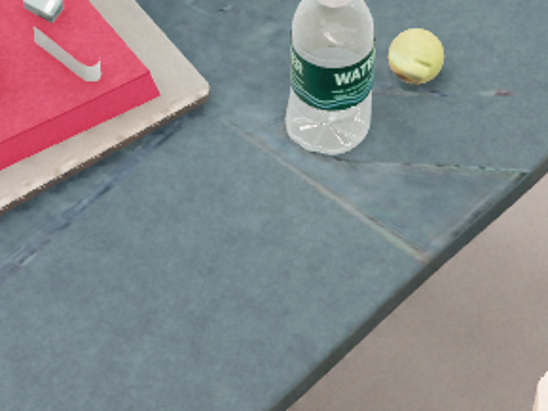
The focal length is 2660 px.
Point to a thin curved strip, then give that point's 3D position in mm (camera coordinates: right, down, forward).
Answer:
[50,46], at (-176, -125, 2101)

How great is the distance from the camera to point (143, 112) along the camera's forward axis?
2.103 metres

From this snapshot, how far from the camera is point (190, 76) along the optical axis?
2126mm

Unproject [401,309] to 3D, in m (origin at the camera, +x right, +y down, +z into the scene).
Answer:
(0.139, 0.114, 2.910)

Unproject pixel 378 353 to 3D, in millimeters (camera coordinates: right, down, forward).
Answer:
(113, 160, 2875)

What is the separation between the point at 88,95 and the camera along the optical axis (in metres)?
2.083

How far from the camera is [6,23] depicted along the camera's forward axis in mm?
2128

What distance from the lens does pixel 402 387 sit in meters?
2.849

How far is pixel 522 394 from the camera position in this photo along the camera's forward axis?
9.326 feet

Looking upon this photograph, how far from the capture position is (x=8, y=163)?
6.787 ft

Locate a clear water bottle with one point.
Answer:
[342, 103]

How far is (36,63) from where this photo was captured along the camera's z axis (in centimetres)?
210.3
